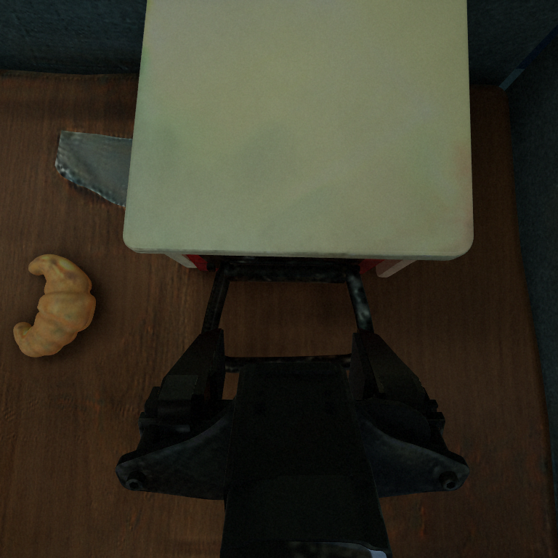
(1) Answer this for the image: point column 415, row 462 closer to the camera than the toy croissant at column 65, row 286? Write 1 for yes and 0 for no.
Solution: 1
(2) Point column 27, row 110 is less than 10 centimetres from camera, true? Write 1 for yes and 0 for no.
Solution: 0
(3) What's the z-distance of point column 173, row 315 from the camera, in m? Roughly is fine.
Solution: 0.28 metres.
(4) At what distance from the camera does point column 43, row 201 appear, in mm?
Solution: 292 millimetres.
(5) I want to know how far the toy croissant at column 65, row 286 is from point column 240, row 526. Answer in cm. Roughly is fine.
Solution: 23 centimetres.
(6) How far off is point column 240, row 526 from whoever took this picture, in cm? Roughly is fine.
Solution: 7 centimetres.
